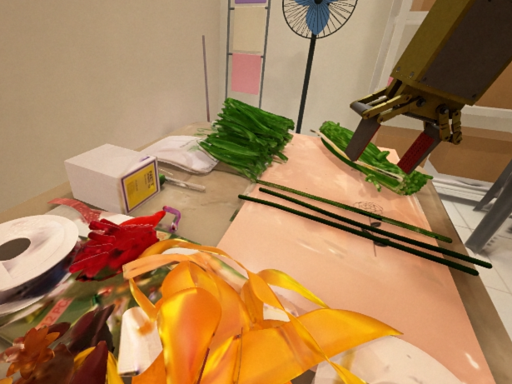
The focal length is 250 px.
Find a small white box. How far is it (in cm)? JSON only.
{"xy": [129, 173], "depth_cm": 36.2}
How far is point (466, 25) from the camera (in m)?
0.241
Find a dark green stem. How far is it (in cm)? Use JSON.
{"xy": [271, 192], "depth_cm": 43.4}
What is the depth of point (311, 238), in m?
0.345
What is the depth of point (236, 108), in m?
0.545
